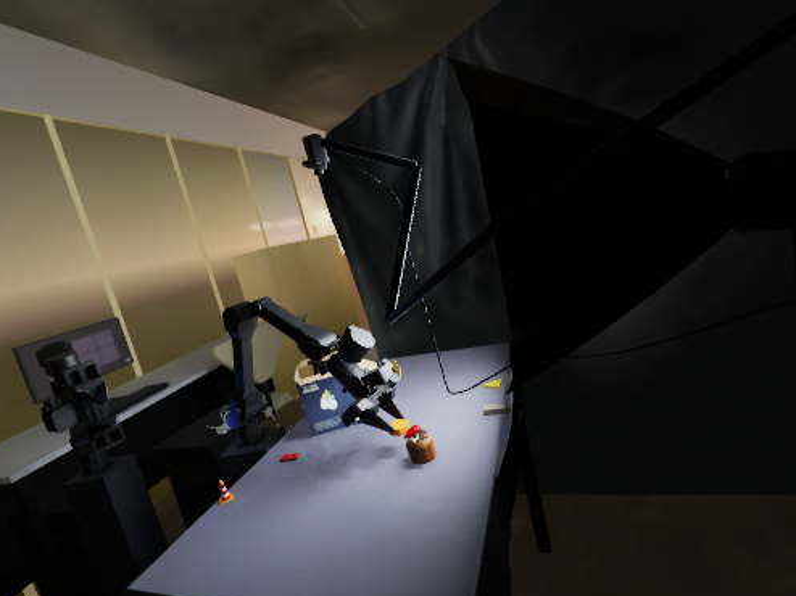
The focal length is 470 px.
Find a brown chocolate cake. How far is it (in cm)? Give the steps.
Pixel: (422, 448)
Endpoints: (415, 425), (424, 463)
Apparent span = sqrt((424 - 415)^2 + (463 - 425)^2) = 39 px
True span ≈ 7.6 cm
Depth = focal length * true span / apparent span = 470 * 7.6 / 39 = 91.6 cm
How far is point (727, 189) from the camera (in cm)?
79.2
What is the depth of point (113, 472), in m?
1.362
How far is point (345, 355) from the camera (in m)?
1.005
